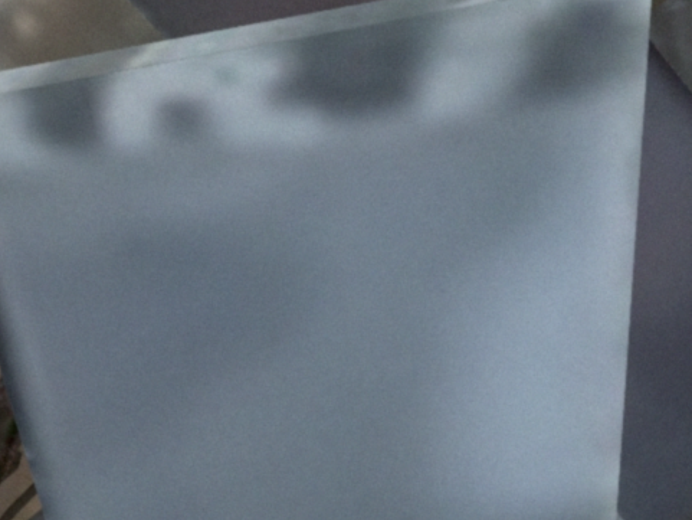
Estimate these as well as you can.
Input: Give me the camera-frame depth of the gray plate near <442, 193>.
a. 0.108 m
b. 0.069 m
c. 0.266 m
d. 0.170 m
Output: b. 0.069 m
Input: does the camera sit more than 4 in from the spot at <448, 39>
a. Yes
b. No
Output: b. No
